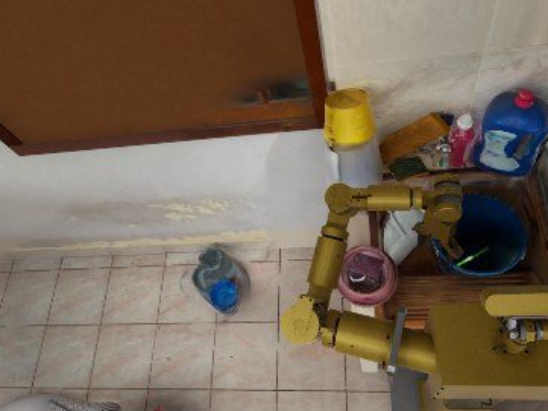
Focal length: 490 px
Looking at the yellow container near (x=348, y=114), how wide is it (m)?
Approximately 0.14 meters.
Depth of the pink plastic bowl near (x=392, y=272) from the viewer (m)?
Approximately 1.54 meters.
